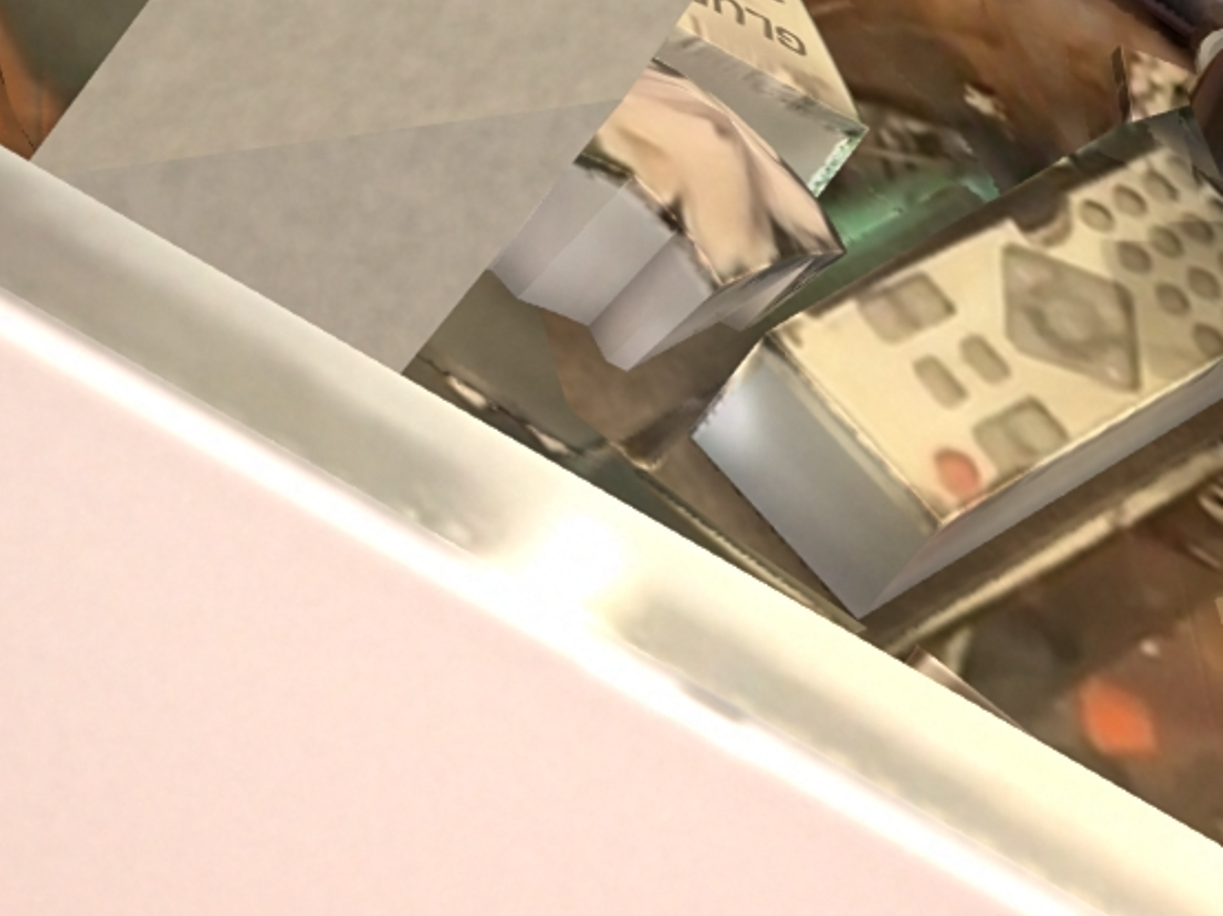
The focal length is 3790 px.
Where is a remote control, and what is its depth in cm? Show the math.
Pixel: (941, 379)
Endpoints: (922, 241), (1072, 488)
Size in pixels = √((1072 - 922)² + (488 - 241)²) = 289 px
Actual size ≈ 4.7 cm
Distance from the camera = focal length × actual size / size in pixels = 3790 × 4.7 / 289 = 61.6 cm
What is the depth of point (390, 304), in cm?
39.9
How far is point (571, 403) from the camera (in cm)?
57.1
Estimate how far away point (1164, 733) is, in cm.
58.9
